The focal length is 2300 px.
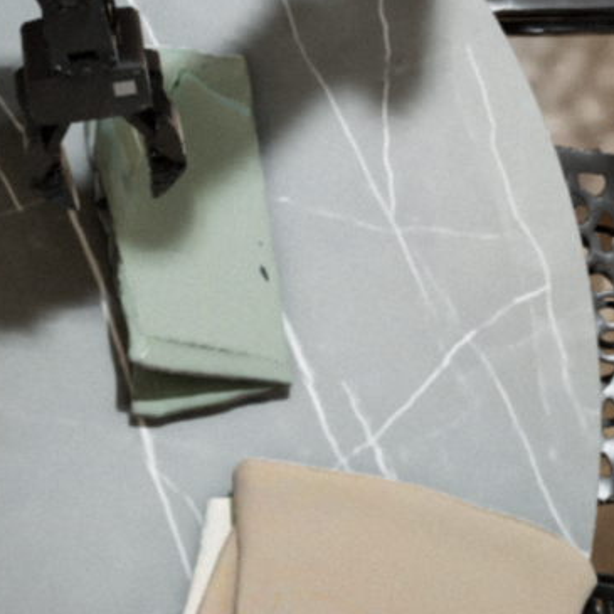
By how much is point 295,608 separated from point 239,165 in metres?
0.332

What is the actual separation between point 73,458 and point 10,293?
133mm

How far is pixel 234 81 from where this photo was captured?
1731 mm

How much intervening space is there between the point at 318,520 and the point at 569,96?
101.8 centimetres

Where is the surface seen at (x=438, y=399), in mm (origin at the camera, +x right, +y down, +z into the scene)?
(100, 70, 1747)

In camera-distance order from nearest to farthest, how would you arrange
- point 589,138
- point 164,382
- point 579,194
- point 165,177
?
point 165,177
point 164,382
point 579,194
point 589,138

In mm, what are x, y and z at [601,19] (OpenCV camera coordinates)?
(273, -267, 2136)

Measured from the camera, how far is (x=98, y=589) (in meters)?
1.706

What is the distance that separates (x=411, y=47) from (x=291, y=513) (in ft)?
1.235

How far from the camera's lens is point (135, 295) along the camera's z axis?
1673 mm

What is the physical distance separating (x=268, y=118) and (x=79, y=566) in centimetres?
36.8

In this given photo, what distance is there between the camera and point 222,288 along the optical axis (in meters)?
1.703

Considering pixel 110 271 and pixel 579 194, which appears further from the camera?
pixel 579 194

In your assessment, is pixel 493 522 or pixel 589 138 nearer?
pixel 493 522

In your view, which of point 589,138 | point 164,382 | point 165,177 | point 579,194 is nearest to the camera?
point 165,177

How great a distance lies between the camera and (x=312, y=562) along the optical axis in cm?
167.2

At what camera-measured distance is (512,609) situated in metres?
1.680

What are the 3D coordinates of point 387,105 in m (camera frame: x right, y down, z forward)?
(0.062, -0.155, 1.771)

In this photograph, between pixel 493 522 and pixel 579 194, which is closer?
pixel 493 522

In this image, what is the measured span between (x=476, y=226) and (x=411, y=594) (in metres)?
0.292

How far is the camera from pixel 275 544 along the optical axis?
1673 mm

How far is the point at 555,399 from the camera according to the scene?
5.759ft

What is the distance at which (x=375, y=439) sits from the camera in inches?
68.46
